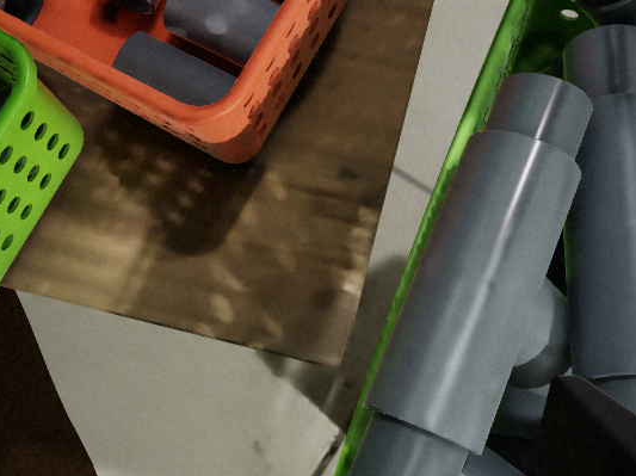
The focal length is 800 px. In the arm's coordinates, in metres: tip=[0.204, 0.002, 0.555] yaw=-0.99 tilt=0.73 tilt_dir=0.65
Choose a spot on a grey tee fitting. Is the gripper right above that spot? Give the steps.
Grey tee fitting: pixel (434, 347)
Spot straight below the gripper: (314, 374)
Gap right in the picture ≈ 0.043 m
Gap up in the picture ≈ 0.011 m
Picture right, in the arm's axes = (cos(yaw), sin(yaw)) = (cos(-0.99), sin(-0.99)) = (0.549, -0.836)
Picture up, in the arm's axes = (-sin(yaw), cos(yaw)) = (0.836, 0.549)
Move = gap right × picture right + gap up × picture up = 0.043 × (0.549, -0.836) + 0.011 × (0.836, 0.549) = (0.033, -0.030) m
Target = tip + move = (0.204, 0.002) + (0.033, -0.030) = (0.237, -0.028) m
Length of the move = √(0.033² + (-0.030)²) = 0.045 m
Lined up (within 0.02 m)? 0.045 ≥ 0.02, so no
